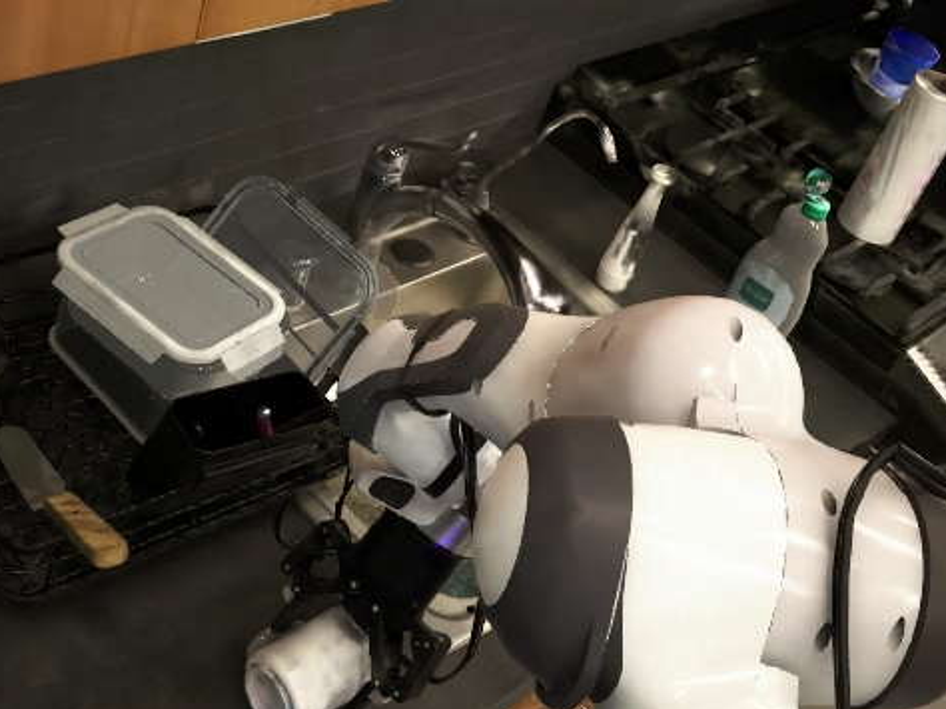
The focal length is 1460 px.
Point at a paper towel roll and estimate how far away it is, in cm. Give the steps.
Pixel: (925, 122)
Edges: (878, 141), (933, 173)
Apparent span = √((933 - 878)² + (173 - 141)²) = 64 px
True span ≈ 7.6 cm
Distance = focal length × true span / apparent span = 1460 × 7.6 / 64 = 173.4 cm
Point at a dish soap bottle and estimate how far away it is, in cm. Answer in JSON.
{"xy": [797, 254], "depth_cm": 164.0}
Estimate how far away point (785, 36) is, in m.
2.238
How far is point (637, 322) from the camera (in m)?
0.683
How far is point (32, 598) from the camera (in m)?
1.138
